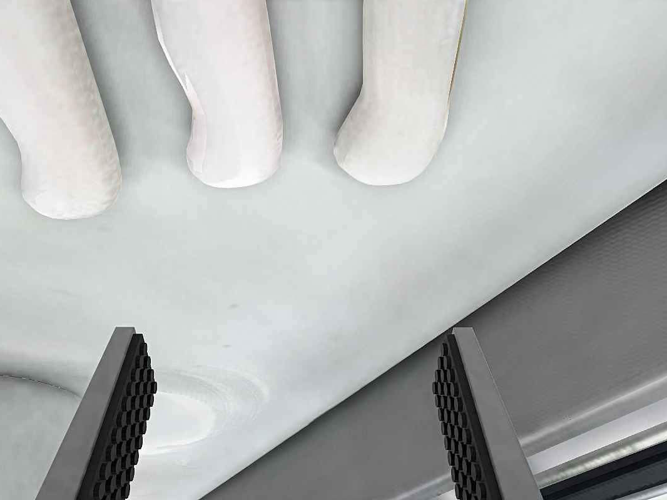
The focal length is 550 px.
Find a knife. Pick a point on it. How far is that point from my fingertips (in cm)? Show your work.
Where the fingertips would meet: at (294, 339), depth ≈ 14.4 cm
Knife: at (402, 139), depth ≈ 18.6 cm
Ahead = object depth − fingertip depth = 18.6 − 14.4 = 4.2 cm
Right of the fingertips ≈ 3.5 cm
Down from the fingertips ≈ -6.0 cm
Straight-line distance = √(ahead² + right² + down²) = √(4.2² + 3.5² + (-6.0)²) = 8.1 cm
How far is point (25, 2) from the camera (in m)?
0.14
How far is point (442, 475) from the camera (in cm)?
32.7
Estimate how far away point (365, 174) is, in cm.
19.9
